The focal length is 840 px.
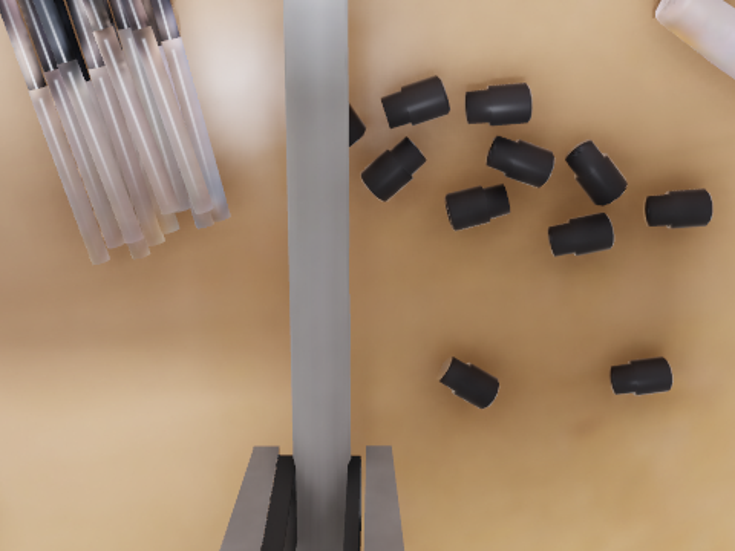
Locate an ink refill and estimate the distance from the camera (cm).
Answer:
[66,63], 15.9 cm

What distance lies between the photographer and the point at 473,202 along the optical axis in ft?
0.560

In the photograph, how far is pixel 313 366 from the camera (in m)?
0.124

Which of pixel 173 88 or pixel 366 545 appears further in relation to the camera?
pixel 173 88

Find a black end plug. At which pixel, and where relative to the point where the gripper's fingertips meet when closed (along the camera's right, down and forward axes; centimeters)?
(460, 210), offset (2.6, -4.7, 3.5)

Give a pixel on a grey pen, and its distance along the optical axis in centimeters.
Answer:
(326, 152), 11.8 centimeters

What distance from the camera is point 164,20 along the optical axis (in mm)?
160

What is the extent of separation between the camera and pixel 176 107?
0.164 m

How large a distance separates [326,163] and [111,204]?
0.226 ft

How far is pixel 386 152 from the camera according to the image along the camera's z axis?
0.554ft

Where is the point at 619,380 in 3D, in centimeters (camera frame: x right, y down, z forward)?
(5.6, 2.3, 18.7)

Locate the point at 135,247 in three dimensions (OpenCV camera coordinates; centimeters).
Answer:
(-4.8, -0.6, 17.5)

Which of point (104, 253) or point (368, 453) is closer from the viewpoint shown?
point (368, 453)

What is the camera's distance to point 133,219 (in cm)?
17.1

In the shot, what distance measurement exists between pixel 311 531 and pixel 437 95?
84 mm

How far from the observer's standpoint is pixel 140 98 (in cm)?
16.5

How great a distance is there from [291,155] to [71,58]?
6.5 centimetres

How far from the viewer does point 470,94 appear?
165mm

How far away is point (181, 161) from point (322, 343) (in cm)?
6.2
